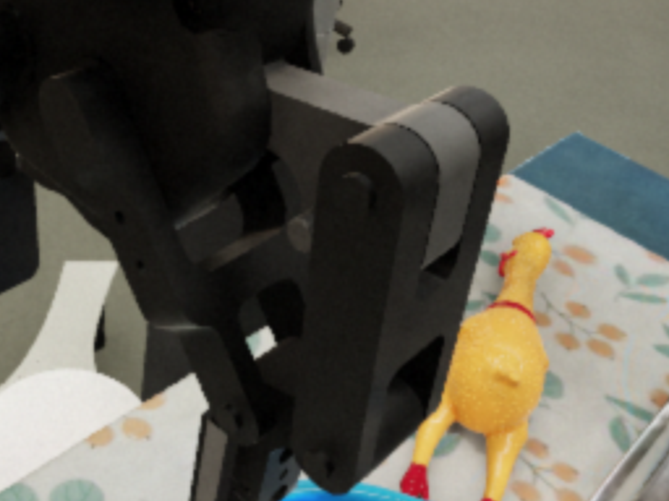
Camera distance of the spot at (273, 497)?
156mm.
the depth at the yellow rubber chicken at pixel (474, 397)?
558mm.
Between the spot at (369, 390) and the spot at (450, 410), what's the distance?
485mm.
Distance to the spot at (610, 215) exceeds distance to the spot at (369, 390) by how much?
755mm.
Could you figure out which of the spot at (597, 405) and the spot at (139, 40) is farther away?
The spot at (597, 405).
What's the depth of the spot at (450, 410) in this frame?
574mm.
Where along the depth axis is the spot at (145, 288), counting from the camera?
121mm.
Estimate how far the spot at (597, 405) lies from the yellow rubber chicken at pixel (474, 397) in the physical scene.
130mm.
